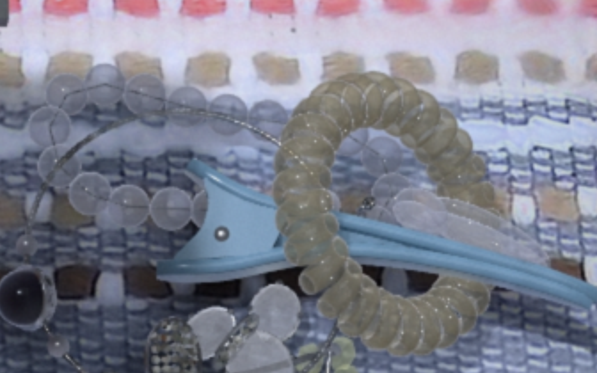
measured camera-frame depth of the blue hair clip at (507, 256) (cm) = 39.0
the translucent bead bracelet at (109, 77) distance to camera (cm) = 40.5
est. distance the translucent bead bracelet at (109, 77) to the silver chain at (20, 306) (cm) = 5.0
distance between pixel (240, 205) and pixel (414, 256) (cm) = 3.2
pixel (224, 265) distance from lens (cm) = 38.8
